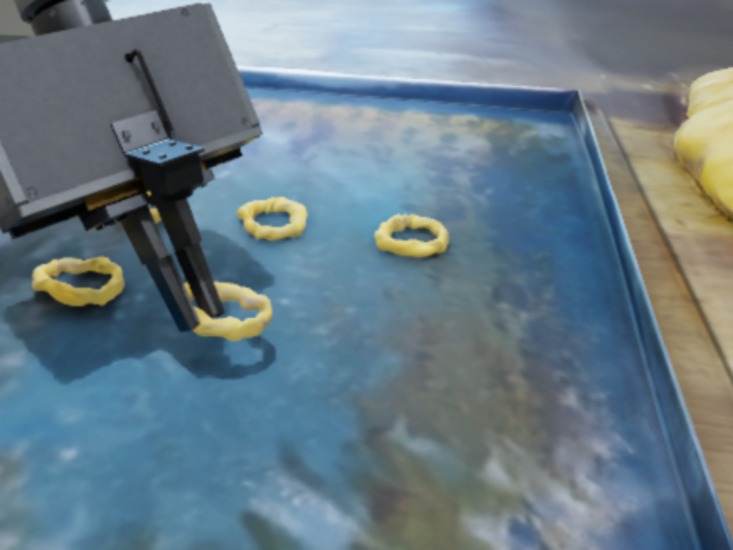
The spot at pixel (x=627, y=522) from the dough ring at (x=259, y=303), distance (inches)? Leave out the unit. 8.8
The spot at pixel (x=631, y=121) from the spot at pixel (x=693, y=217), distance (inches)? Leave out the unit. 8.2
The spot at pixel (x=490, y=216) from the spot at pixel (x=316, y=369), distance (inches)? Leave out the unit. 9.4
